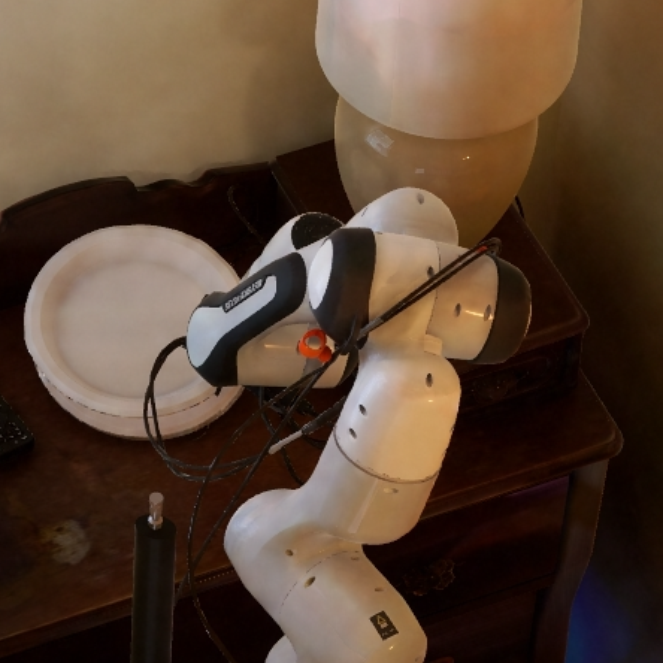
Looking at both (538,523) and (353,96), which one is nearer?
(353,96)

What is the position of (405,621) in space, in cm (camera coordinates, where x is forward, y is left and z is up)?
(372.4, -7.2, -28.2)

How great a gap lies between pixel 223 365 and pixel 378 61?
1.253ft

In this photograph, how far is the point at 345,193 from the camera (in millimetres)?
4509

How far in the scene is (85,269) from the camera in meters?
4.41

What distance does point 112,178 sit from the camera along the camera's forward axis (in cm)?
445.5

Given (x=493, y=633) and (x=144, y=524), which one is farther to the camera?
(x=493, y=633)

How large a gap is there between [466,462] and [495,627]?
344 millimetres

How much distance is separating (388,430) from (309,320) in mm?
287

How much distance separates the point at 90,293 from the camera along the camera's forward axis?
4.39 m

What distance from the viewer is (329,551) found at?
3761mm

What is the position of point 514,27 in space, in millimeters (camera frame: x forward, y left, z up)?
(4050, -193, 321)

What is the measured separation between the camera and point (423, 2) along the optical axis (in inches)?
157.89

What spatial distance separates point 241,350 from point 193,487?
0.42 m

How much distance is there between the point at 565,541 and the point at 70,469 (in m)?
0.61

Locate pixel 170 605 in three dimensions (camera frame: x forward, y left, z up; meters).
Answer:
(3.321, 0.139, -0.237)

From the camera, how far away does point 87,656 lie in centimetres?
428.6

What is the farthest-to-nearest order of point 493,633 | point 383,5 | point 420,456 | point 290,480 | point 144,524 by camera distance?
point 493,633, point 290,480, point 383,5, point 420,456, point 144,524

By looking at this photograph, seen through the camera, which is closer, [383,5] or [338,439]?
[338,439]

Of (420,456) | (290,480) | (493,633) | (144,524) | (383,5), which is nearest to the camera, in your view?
(144,524)

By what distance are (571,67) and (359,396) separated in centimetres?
71.7

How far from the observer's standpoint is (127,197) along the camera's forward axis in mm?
4471

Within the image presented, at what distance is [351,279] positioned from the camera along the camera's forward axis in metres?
3.62
